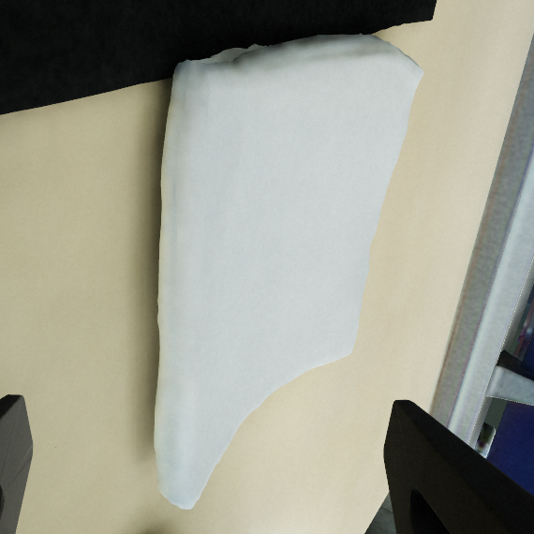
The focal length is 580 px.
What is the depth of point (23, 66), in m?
0.124
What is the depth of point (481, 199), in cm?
62.9
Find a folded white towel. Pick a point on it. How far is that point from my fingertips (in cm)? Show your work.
Where the fingertips would meet: pixel (209, 422), depth ≈ 10.6 cm
Folded white towel: pixel (304, 171), depth ≈ 22.2 cm
Forward = object depth - fingertip depth = 22.2 - 10.6 = 11.6 cm
Right of the fingertips ≈ 3.3 cm
Down from the fingertips ≈ -6.2 cm
Distance = sqrt(forward^2 + right^2 + down^2) = sqrt(11.6^2 + 3.3^2 + (-6.2)^2) = 13.6 cm
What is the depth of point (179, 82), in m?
0.156
